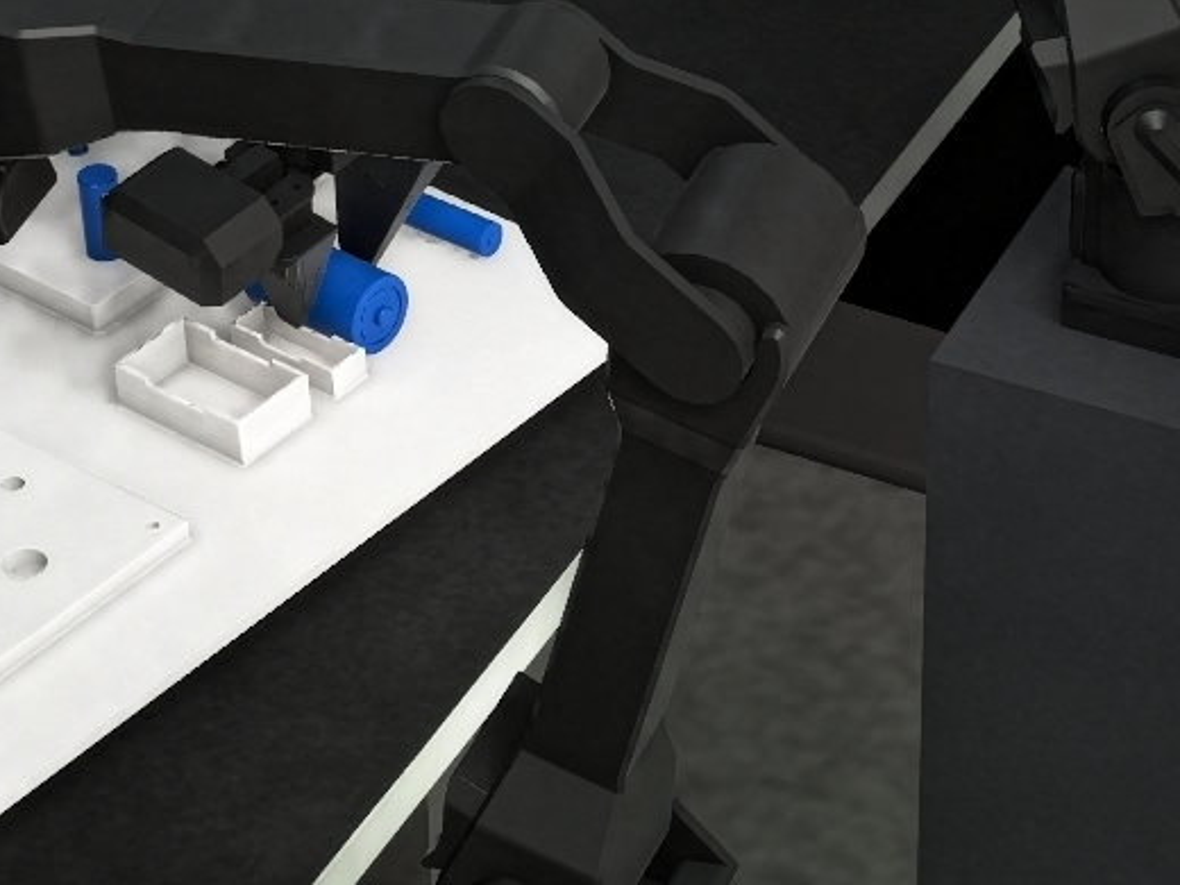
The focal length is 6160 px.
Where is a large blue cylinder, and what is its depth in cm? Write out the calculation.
Location: (348, 284)
Edge pixels: (345, 339), (375, 265)
Apparent span = √((375 - 345)² + (339 - 265)²) = 80 px
Real span ≈ 3.1 cm
Distance = focal length · real span / apparent span = 6160 · 3.1 / 80 = 238.7 cm
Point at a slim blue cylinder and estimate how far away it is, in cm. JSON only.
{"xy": [477, 234], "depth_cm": 241.9}
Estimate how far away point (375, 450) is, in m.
2.330
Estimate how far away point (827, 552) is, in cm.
362.4
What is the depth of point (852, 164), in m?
2.504
